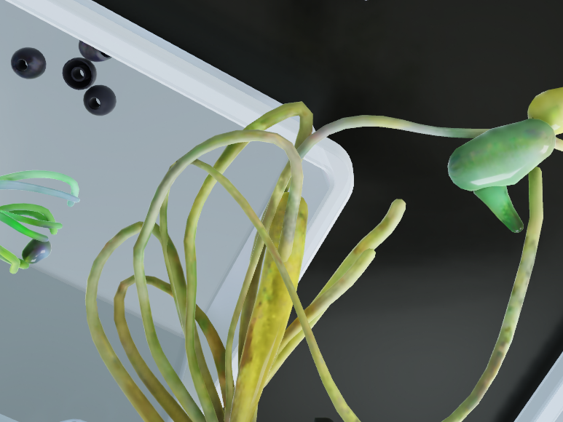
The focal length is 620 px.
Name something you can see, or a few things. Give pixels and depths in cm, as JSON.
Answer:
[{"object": "yellow earphones", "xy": [489, 167], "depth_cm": 8.3}]

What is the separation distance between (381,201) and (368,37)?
0.06 m

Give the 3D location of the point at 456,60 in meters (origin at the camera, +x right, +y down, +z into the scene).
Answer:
(0.060, -0.051, 0.210)

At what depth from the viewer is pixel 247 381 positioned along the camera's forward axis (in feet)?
0.27

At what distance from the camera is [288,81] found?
215 mm

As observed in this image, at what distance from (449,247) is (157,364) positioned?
0.539 feet

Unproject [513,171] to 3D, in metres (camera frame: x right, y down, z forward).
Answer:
(0.031, -0.005, 0.082)

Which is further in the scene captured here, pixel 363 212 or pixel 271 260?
pixel 363 212

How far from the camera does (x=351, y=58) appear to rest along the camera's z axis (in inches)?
8.32

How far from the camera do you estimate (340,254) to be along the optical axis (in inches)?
9.26

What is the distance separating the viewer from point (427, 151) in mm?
221

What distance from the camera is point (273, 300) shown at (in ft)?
0.28

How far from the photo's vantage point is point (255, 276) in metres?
0.09

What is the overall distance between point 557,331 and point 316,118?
5.05 inches

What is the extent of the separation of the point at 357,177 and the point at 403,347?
2.92 inches

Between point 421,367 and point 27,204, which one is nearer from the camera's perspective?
point 27,204

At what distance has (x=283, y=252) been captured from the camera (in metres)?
0.09

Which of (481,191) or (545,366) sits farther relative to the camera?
(545,366)
